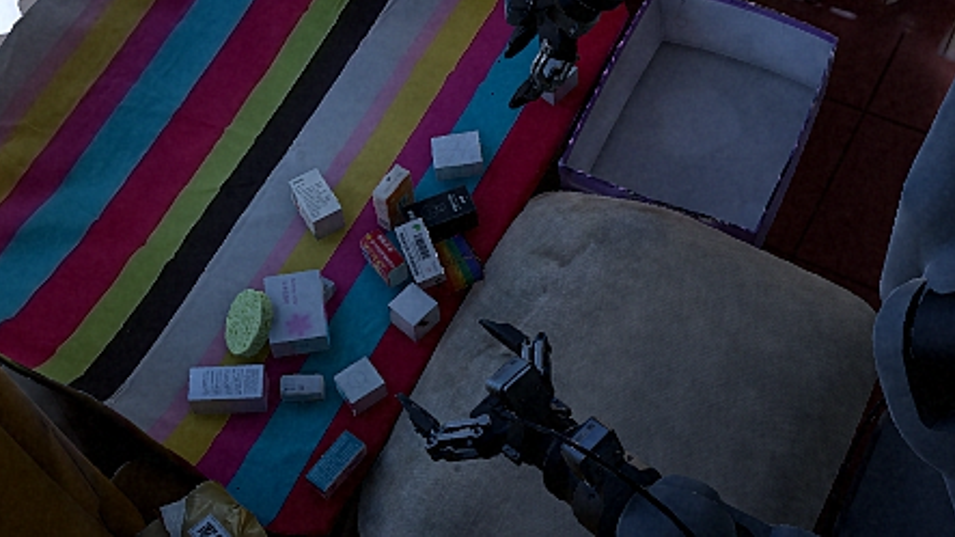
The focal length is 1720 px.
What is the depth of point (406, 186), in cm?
202.9
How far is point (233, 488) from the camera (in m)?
1.895
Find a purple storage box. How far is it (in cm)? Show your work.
Location: (688, 93)
Edge pixels: (603, 75), (801, 151)
Span in pixels = √((801 - 603)² + (151 - 75)²) = 212 px
Real span ≈ 25.7 cm
Distance from the camera = focal length × real span / span in pixels = 1720 × 25.7 / 212 = 208.5 cm
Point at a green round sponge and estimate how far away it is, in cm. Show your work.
Location: (251, 311)
Edge pixels: (243, 355), (254, 289)
Span in pixels = √((254 - 243)² + (355 - 289)²) = 67 px
Real span ≈ 7.6 cm
Distance from the camera = focal length × real span / span in pixels = 1720 × 7.6 / 67 = 195.1 cm
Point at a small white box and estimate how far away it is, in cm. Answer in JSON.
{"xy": [363, 380], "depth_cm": 191.4}
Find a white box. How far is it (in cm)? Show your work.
Location: (322, 214)
Edge pixels: (299, 175), (334, 232)
Span in pixels = √((334 - 299)² + (232 - 175)²) = 67 px
Real span ≈ 8.0 cm
Distance from the camera = focal length × real span / span in pixels = 1720 × 8.0 / 67 = 205.4 cm
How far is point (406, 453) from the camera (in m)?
1.871
